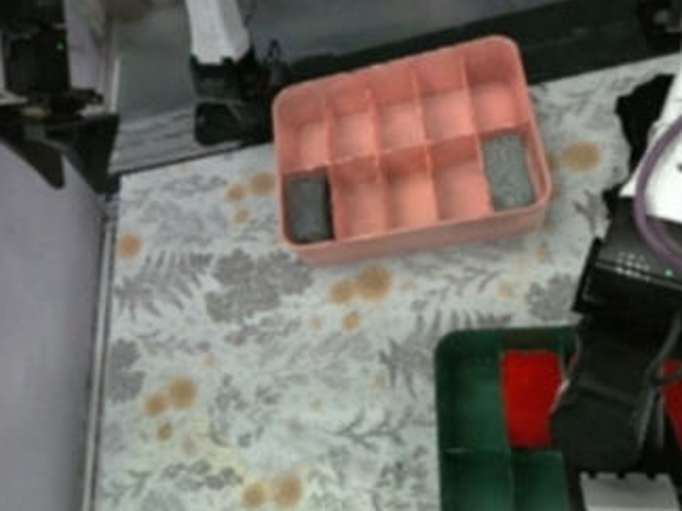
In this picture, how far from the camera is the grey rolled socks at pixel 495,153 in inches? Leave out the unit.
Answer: 32.4
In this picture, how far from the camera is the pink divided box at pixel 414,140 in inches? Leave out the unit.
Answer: 36.4
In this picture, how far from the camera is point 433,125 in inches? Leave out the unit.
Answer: 36.5
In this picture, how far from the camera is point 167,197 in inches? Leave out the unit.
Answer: 38.8
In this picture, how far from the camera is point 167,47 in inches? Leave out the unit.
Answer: 43.5
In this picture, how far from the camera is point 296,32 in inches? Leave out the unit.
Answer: 41.3
